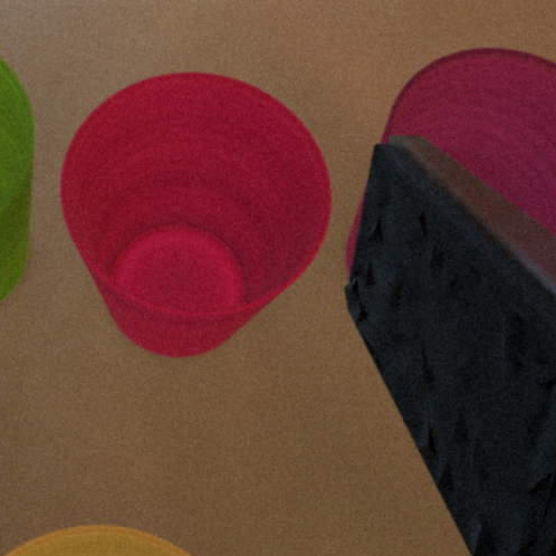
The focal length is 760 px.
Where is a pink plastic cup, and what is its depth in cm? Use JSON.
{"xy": [200, 229], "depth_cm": 29.2}
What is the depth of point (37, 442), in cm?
26.7
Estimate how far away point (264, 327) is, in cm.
28.6
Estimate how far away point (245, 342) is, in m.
0.284
